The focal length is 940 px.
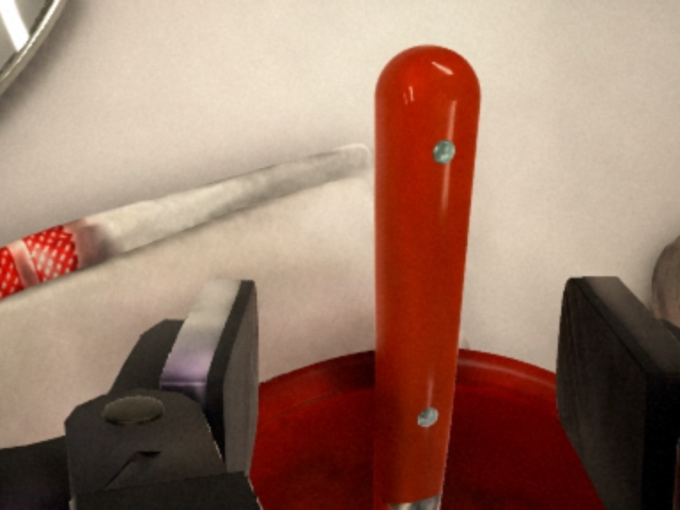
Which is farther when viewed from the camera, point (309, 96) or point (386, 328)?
point (309, 96)

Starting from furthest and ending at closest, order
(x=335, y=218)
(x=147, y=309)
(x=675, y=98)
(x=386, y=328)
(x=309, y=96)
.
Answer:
(x=675, y=98), (x=309, y=96), (x=335, y=218), (x=147, y=309), (x=386, y=328)

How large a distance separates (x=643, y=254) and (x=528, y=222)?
4.1cm

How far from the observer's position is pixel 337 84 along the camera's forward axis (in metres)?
0.267

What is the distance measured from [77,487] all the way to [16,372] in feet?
0.440

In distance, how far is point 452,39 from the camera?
28.3 centimetres

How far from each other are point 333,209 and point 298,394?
7.1cm

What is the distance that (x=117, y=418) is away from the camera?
0.271 feet

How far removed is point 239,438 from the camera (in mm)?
107

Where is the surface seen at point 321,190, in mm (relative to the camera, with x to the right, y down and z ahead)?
(-5, -16, 231)

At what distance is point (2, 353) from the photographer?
0.644ft

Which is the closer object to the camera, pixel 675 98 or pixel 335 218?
pixel 335 218

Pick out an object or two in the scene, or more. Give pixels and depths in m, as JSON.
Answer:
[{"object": "red-handled spoon", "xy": [420, 300], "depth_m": 0.161}]

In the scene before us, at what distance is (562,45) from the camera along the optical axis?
0.297 meters

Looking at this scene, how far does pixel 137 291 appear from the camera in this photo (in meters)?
0.209

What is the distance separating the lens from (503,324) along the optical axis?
10.55 inches

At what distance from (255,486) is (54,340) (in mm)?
53

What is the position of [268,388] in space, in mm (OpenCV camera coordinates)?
(-13, 24, 169)
